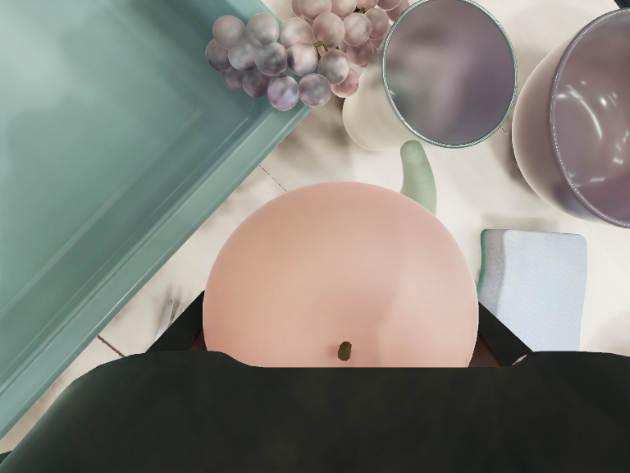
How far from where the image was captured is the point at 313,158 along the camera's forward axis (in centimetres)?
32.8

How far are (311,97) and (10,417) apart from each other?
0.208m

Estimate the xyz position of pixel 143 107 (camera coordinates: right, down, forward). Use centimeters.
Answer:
(-10.6, -8.0, 29.5)

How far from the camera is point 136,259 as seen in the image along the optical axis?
234mm

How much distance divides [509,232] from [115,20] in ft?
0.956

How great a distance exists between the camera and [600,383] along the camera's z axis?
2.8 cm

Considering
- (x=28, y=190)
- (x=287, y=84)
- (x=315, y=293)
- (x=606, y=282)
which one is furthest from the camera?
(x=606, y=282)

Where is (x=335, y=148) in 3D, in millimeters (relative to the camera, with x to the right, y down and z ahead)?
(14, -61, 331)

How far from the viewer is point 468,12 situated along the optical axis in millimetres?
245

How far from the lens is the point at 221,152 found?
0.306 m

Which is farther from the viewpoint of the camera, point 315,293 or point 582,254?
point 582,254

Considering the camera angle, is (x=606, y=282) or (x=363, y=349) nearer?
(x=363, y=349)

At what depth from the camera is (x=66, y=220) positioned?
0.286 m

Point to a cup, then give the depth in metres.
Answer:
(450, 72), 0.287 metres

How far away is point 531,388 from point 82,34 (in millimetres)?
326

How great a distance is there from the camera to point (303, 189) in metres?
0.120

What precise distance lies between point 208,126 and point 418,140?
13.9 cm

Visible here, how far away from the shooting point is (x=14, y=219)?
0.279 metres
